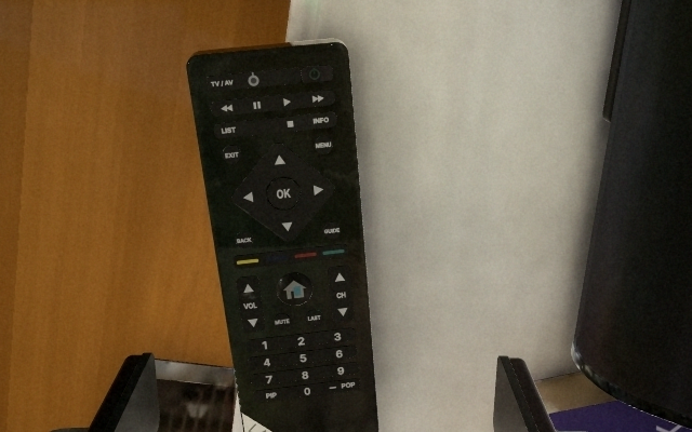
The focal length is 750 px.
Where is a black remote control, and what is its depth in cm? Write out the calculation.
Position in the image: (268, 241)
Edges: (214, 247), (364, 234)
Apparent span = √((364 - 214)² + (247 - 234)²) = 151 px
True span ≈ 5.5 cm
Distance = focal length × true span / apparent span = 750 × 5.5 / 151 = 27.3 cm
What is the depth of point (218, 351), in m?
1.043
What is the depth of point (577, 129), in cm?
29.9
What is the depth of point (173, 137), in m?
0.928
